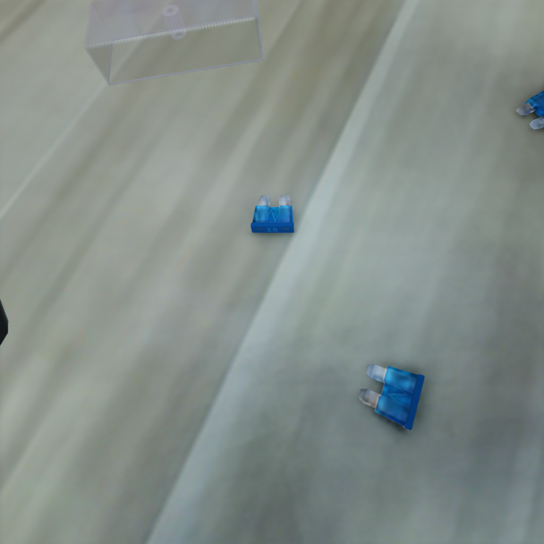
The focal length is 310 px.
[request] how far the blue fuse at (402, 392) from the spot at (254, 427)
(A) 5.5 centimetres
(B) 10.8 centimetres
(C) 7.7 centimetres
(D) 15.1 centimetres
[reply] A
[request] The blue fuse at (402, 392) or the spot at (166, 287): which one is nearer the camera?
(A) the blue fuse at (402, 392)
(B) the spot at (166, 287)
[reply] A
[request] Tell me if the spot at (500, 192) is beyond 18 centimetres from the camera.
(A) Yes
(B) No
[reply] B
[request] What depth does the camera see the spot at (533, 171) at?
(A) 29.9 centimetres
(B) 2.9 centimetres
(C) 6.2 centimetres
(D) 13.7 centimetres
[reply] D
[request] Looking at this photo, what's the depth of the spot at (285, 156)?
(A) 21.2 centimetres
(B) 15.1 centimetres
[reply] B
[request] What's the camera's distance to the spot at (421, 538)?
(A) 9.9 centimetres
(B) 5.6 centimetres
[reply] A
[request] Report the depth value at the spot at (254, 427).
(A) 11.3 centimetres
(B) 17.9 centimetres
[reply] A
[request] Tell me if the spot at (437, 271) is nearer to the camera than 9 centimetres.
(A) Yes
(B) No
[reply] B
